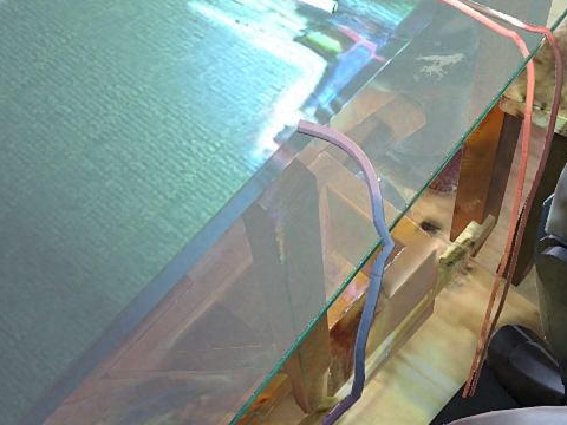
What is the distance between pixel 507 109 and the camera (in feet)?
2.499

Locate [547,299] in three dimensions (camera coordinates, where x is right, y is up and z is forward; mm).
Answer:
(214, -70, 740)

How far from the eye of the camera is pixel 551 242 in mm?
661

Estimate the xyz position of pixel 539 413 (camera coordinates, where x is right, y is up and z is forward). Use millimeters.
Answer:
(97, -77, 346)

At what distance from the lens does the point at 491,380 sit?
0.985 metres

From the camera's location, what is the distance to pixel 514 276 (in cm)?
103.6

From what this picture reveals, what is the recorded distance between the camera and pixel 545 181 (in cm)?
87.6

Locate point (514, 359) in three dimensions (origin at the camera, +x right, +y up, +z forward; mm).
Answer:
(247, -157, 973)

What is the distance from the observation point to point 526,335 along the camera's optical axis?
990 mm

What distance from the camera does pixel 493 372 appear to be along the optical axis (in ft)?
3.238

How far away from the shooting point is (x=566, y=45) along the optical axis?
0.764 metres

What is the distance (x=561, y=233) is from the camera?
0.640m
